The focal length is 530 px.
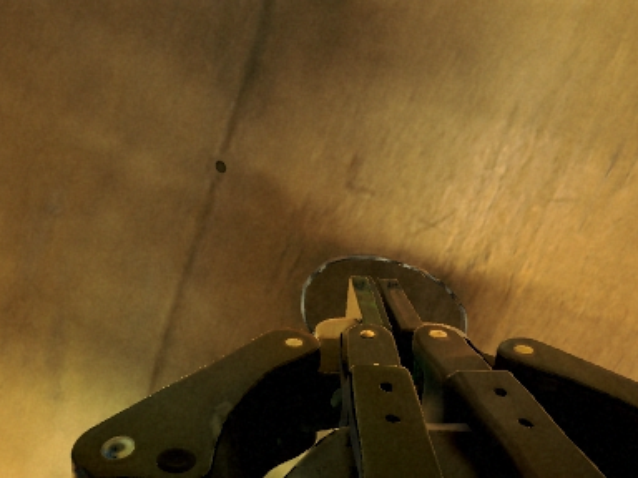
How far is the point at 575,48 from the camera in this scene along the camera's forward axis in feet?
0.52

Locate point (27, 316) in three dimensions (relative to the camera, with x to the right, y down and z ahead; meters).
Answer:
(-0.098, 0.026, 0.173)

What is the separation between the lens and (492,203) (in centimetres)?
17.2

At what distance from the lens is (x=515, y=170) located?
169 mm

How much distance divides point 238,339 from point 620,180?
13.3cm

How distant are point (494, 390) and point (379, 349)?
26 mm

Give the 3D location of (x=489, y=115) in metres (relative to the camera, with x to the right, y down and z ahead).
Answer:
(0.051, -0.037, 0.164)

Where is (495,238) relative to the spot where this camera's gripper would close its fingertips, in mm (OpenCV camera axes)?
(41, -22, 1)

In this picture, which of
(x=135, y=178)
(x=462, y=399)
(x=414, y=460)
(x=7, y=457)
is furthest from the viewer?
(x=7, y=457)

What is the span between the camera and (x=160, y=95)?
0.510 feet

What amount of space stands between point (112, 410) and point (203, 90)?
0.384 feet

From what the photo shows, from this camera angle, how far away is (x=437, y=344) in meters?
0.12

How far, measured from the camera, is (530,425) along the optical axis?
92 millimetres

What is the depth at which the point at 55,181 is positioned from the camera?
161 mm

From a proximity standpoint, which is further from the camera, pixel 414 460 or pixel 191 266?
pixel 191 266

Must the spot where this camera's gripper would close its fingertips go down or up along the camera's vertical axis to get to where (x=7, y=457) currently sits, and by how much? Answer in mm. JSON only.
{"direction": "down", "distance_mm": 58}

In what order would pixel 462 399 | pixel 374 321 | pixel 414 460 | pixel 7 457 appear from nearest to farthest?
pixel 414 460 → pixel 462 399 → pixel 374 321 → pixel 7 457

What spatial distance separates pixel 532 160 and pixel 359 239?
0.192 ft

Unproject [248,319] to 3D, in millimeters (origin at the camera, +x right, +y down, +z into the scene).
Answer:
(-24, 27, 179)

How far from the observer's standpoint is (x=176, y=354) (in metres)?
0.18

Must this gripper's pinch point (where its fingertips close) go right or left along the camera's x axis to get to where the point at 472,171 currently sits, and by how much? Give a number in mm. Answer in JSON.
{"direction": "right", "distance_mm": 31}

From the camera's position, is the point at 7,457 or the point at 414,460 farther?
the point at 7,457

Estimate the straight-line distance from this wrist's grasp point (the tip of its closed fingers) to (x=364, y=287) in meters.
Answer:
0.02

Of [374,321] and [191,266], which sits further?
[191,266]

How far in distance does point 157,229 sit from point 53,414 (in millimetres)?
81

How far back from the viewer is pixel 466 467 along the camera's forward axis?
0.09 metres

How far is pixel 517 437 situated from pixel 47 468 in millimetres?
178
